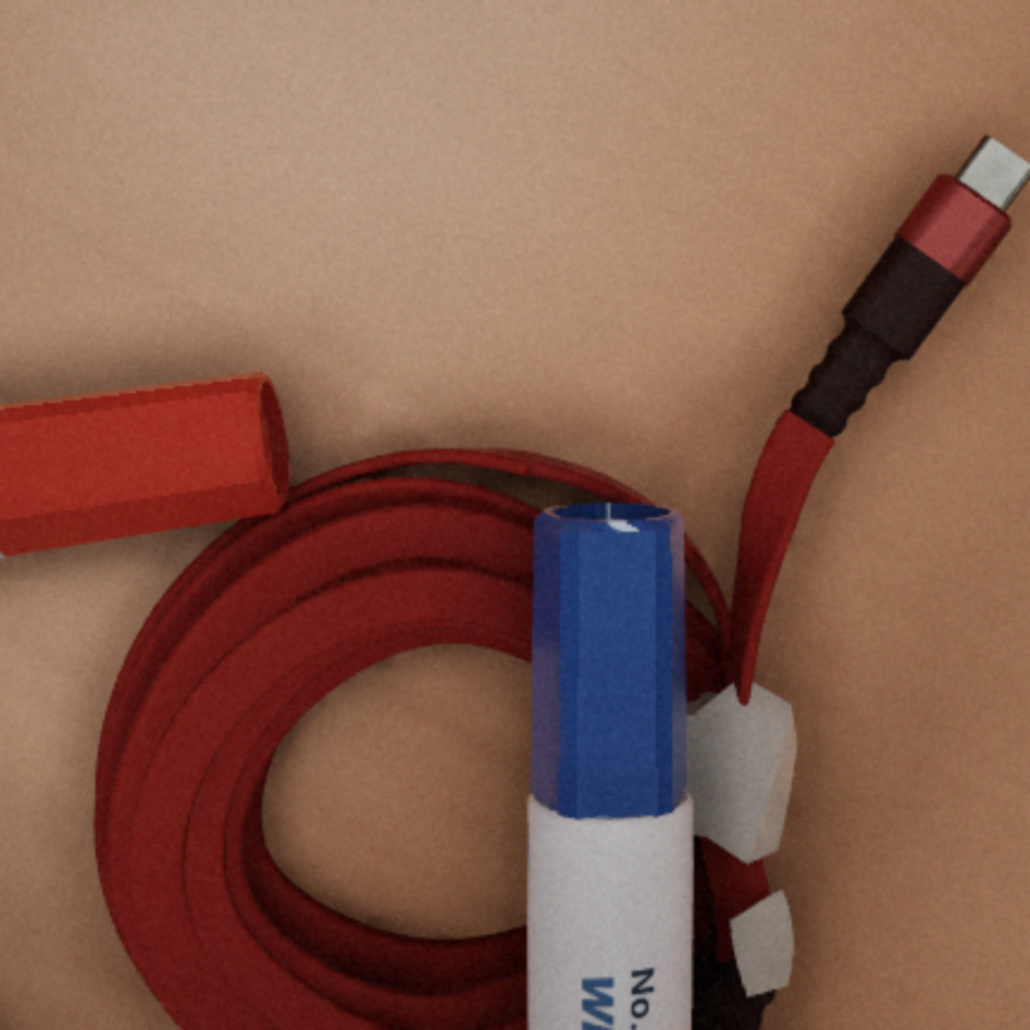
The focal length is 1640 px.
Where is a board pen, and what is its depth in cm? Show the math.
Location: (613, 935)
Edges: (526, 909), (691, 909)
Apparent span = 691 − 526 = 165 px
Actual span ≈ 1.8 cm
Distance from the camera = focal length × actual span / apparent span = 1640 × 1.8 / 165 = 17.9 cm
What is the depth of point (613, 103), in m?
0.18
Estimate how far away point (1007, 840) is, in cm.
20.4
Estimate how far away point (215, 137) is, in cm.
18.4
